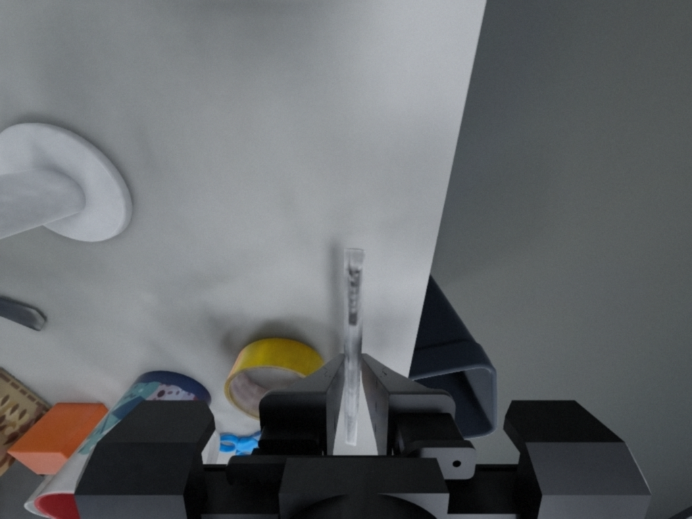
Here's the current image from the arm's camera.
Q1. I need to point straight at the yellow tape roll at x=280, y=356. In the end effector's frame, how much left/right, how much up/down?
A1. Left 6.1 centimeters and down 1.7 centimeters

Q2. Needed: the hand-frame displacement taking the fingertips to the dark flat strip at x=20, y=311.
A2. Left 28.3 centimeters, up 2.0 centimeters and forward 3.6 centimeters

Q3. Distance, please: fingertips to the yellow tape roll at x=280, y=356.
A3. 6.9 centimeters

